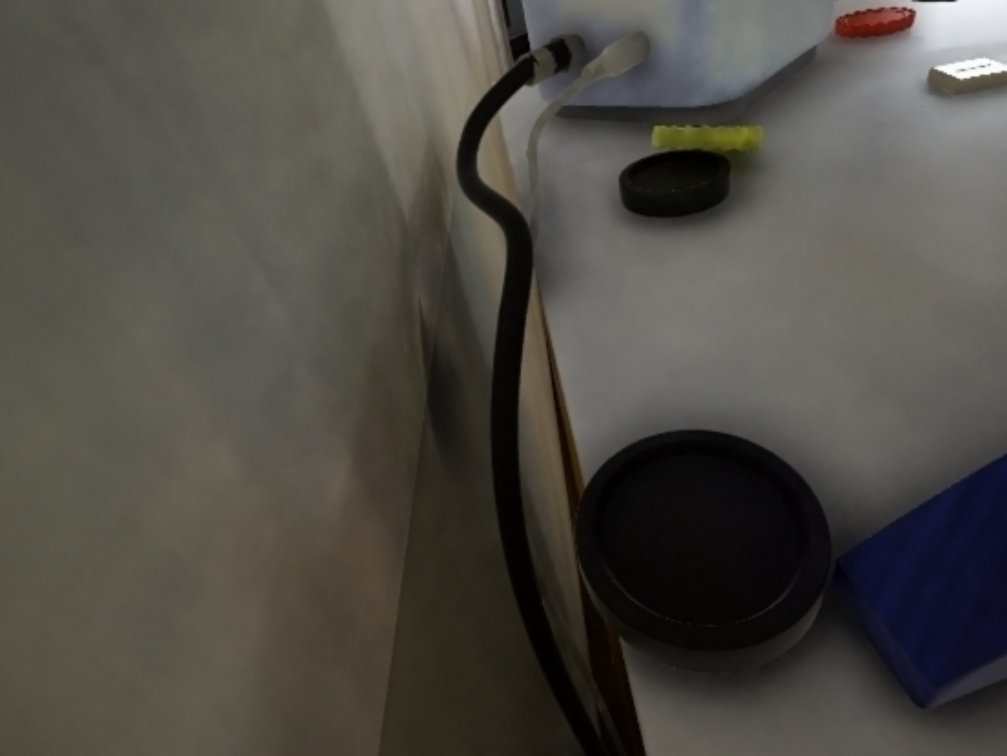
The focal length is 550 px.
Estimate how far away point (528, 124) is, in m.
0.24
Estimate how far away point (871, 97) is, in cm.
19.3
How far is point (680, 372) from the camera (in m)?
0.10
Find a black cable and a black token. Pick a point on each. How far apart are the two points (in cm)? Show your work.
Black cable: at (481, 119), depth ≈ 18.3 cm
Black token: at (692, 536), depth ≈ 7.1 cm
Difference in the image plane ≈ 11.0 cm
Depth difference = 18.3 - 7.1 = 11.2 cm
Straight-line distance = √(difference in the image plane² + depth difference²) = √(11.0² + 11.2²) = 15.7 cm
